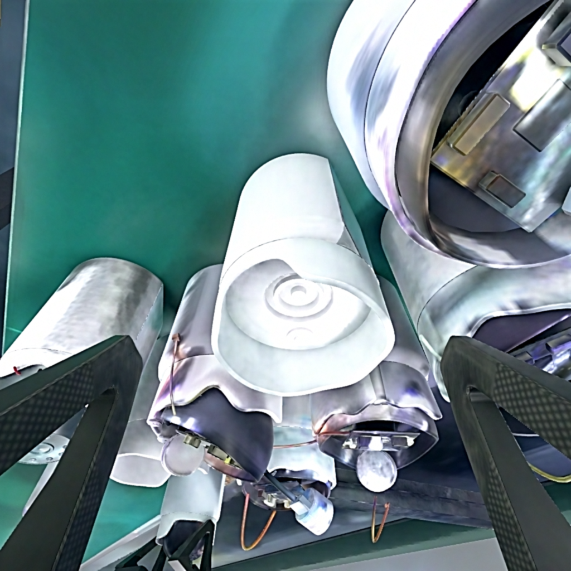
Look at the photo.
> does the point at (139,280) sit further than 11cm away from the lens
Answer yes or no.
yes
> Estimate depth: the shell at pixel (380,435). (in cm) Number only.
18.4
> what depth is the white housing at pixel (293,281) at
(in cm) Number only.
16.0
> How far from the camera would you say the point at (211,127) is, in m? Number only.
0.191
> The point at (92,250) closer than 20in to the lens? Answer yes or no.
yes
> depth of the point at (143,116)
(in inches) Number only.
7.4
